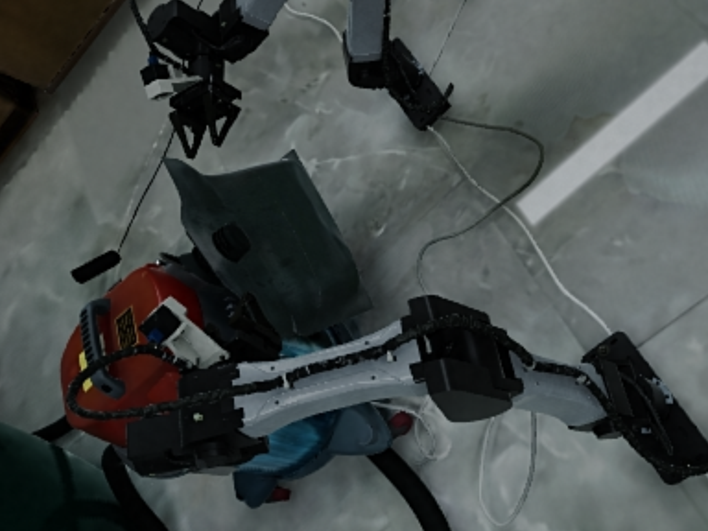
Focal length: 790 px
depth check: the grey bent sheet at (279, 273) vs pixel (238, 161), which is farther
That's pixel (238, 161).
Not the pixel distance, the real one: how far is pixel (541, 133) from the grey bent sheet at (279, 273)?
About 47 centimetres apart.
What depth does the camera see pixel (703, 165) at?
Maybe 108 centimetres.
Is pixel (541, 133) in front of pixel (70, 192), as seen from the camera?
Yep
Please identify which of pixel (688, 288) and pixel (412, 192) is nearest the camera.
Pixel (688, 288) is closest.
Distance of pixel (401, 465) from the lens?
It's about 119 centimetres away.
